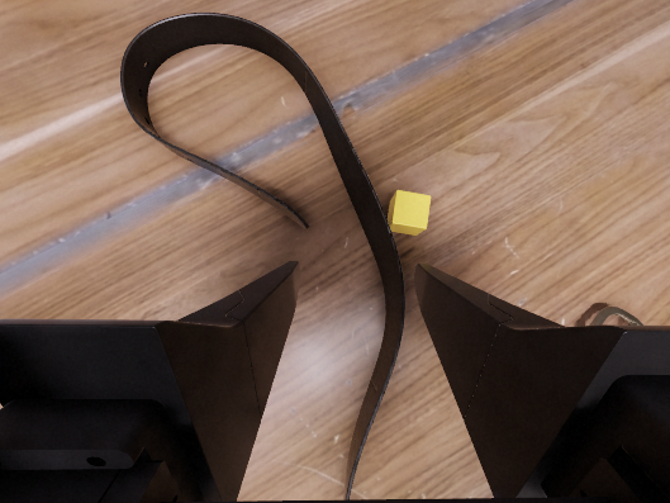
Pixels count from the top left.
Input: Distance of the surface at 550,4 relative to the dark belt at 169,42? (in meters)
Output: About 0.344 m, straight-line.
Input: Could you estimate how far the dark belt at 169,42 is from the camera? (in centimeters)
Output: Its depth is about 21.2 cm.
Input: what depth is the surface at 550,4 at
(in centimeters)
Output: The depth is 22.0 cm.
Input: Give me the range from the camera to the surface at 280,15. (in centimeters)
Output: It's 22.4 cm away.
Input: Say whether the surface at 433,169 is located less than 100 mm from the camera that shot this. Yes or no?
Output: No
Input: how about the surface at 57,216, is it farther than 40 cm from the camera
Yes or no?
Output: No
